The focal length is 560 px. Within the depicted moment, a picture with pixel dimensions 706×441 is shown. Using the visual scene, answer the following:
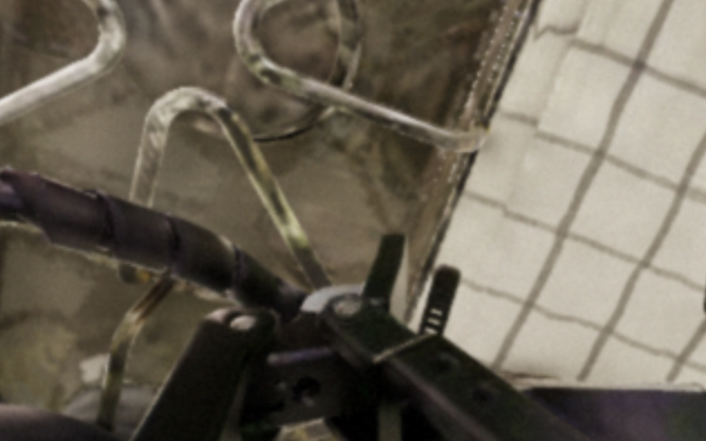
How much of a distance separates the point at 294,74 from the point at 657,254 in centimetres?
16.3

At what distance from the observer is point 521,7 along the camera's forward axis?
199mm

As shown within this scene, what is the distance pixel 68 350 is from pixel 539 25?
0.943 ft

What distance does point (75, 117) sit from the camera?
0.280 m

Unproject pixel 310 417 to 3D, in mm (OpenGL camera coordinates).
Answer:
(-6, -38, -115)

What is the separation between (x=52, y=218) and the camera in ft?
0.361

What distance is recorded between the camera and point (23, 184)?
107 mm

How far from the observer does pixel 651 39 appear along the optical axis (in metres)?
0.187

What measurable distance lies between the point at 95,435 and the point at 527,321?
0.179 metres

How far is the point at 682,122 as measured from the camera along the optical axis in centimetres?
19.5

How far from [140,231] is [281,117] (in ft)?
0.363

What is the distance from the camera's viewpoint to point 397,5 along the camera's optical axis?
0.745ft

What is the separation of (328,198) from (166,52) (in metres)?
0.090

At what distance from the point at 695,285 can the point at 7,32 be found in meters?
0.315

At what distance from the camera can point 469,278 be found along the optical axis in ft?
0.793

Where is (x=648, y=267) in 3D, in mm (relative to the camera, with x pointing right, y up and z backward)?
(128, -21, -221)

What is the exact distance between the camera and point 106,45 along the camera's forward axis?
0.201 m

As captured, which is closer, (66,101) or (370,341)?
(370,341)

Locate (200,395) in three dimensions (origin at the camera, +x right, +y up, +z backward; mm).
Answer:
(-21, -26, -93)
